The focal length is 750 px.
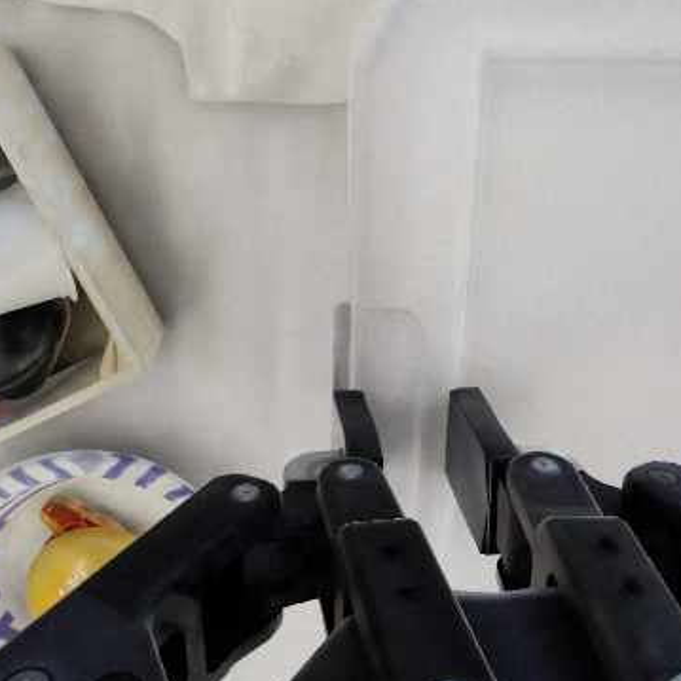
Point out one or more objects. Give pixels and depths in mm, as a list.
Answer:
- toy food (73,515): 344 mm

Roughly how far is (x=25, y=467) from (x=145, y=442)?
5.8 centimetres

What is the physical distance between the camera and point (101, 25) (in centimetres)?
30.4

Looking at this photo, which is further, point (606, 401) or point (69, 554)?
point (69, 554)

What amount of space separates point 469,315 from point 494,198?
2.6 centimetres

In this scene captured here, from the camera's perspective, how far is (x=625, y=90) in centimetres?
16.2

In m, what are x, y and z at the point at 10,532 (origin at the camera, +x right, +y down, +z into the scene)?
(-0.162, 0.094, 0.355)

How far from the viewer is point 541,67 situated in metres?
0.158

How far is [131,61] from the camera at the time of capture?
30.9 centimetres

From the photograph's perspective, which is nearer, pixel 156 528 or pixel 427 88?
pixel 156 528

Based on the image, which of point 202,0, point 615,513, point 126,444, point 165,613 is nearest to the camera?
point 165,613

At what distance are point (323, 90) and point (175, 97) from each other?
0.215 ft

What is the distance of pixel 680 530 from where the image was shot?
0.408 ft

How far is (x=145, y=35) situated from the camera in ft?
1.006

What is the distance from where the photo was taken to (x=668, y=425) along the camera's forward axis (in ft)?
0.623

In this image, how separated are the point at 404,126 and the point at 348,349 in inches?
2.01

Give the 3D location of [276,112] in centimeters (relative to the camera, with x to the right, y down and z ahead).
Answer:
(-2.7, -9.5, 32.0)

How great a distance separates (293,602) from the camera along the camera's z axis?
125 mm
